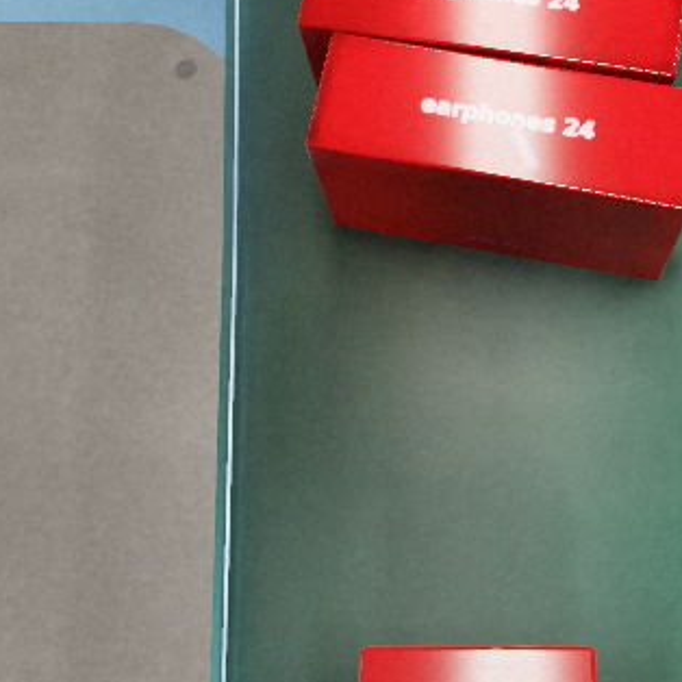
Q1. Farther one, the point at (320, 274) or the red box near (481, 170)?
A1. The point at (320, 274)

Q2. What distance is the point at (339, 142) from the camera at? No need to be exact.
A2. 0.33 m

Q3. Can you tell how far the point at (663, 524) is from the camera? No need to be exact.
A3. 0.35 m

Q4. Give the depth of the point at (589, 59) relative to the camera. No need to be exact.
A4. 0.33 m

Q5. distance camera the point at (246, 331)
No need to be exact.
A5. 0.39 m

